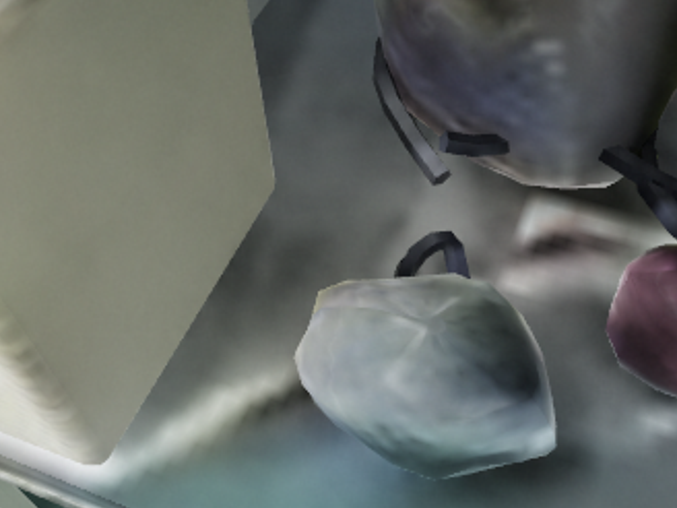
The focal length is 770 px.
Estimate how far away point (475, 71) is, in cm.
22.0
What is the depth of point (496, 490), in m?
0.218
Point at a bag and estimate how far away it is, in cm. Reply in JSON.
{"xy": [432, 347], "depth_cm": 18.7}
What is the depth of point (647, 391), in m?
0.236
